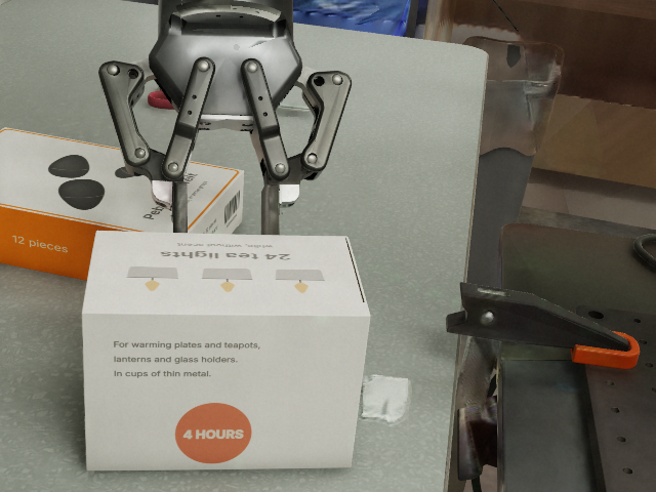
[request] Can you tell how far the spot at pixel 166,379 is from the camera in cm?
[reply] 46.0
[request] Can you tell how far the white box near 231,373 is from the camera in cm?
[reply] 46.3
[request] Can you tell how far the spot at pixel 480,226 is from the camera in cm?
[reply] 220.6
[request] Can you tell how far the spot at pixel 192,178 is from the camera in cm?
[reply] 70.0
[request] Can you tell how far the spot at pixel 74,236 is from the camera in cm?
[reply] 63.1
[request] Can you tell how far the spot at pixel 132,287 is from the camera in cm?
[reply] 46.2
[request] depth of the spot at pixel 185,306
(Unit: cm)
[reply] 45.1
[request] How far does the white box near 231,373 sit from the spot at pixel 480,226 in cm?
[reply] 178.8
